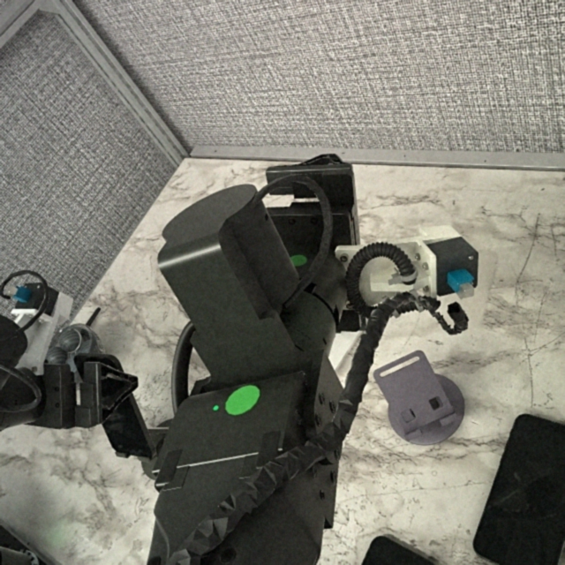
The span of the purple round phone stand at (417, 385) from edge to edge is 8 cm.
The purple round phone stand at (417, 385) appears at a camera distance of 57 cm.
